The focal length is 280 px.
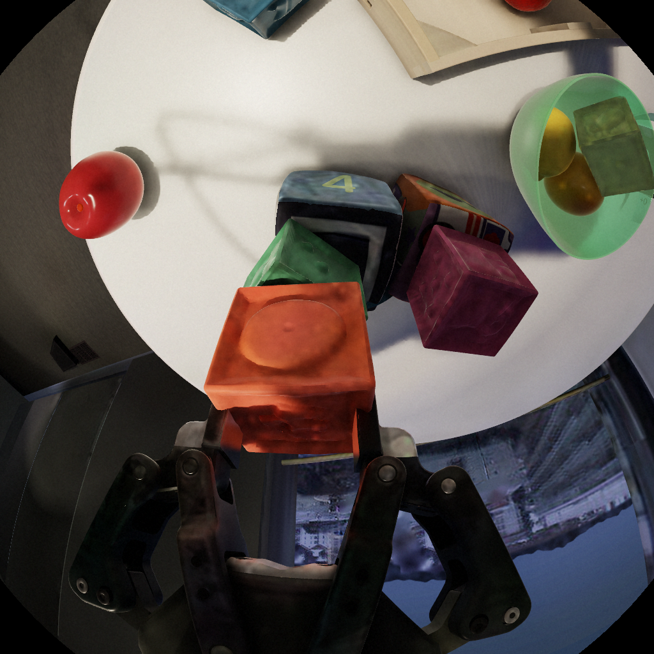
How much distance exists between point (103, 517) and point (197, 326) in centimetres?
29.1

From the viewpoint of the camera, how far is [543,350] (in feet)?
1.185

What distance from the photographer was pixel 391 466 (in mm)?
73

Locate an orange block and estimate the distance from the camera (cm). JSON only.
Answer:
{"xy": [266, 357], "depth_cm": 9.0}

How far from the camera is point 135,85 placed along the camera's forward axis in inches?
5.29

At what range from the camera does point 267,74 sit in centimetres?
14.7

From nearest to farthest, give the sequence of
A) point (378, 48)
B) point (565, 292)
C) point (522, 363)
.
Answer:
point (378, 48) < point (565, 292) < point (522, 363)

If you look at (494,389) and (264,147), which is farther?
(494,389)

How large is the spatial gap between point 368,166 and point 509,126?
0.133 m

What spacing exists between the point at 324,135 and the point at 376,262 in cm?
11.2

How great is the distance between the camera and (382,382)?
402 millimetres

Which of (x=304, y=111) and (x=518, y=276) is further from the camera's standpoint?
(x=304, y=111)

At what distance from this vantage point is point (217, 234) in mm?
242

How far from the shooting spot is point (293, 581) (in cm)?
5.1

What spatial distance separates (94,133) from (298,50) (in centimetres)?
19.5

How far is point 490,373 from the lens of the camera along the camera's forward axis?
15.58 inches

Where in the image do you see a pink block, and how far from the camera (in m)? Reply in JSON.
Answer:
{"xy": [465, 315], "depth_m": 0.137}

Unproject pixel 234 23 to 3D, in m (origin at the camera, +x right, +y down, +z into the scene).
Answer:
(-0.068, -0.221, 0.113)

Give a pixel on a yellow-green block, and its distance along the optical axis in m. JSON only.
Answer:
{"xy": [591, 145], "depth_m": 0.104}

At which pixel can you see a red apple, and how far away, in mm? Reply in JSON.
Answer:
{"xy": [97, 204], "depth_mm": 147}

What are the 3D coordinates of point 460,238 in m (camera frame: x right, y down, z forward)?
(0.081, -0.054, 0.155)
